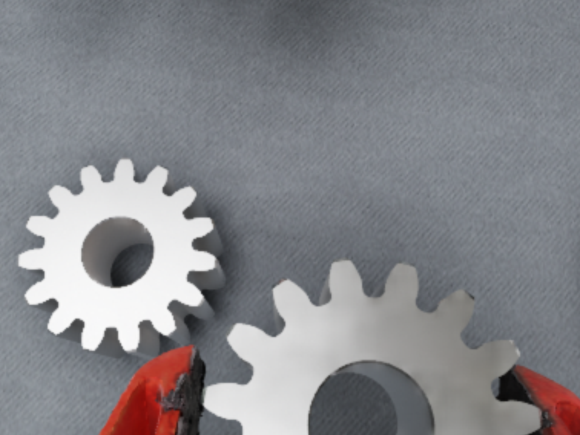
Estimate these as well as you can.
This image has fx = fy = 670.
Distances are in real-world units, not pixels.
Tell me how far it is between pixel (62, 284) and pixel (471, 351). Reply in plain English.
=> Pixel (471, 351) lies at a distance from pixel (62, 284) of about 8.9 cm.
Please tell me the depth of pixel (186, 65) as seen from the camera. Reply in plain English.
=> Pixel (186, 65) lies at roughly 18.1 cm from the camera.
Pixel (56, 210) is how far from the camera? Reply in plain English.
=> The range from the camera to pixel (56, 210) is 17.0 cm.
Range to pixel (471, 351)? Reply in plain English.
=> From the viewpoint of this photo, pixel (471, 351) is 8.5 cm away.
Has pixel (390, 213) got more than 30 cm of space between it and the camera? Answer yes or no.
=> No.
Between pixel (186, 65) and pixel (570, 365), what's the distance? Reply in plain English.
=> The Euclidean distance from pixel (186, 65) to pixel (570, 365) measures 12.5 cm.
